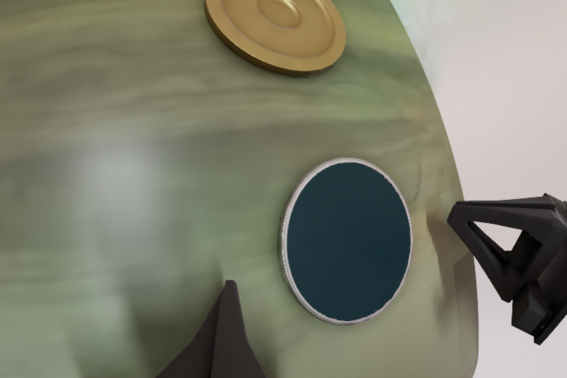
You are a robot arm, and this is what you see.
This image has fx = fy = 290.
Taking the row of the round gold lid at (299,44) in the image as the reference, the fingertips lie below it.
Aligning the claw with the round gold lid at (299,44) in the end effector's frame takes 3.7 cm right and 7.7 cm up.
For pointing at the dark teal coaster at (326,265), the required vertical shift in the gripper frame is down.
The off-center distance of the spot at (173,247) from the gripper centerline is 3.2 cm left.
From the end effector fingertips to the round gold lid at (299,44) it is 16.1 cm.
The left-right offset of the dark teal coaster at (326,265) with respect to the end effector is 4.8 cm right.
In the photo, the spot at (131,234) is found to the left of the gripper.
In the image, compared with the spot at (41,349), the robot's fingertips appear higher.
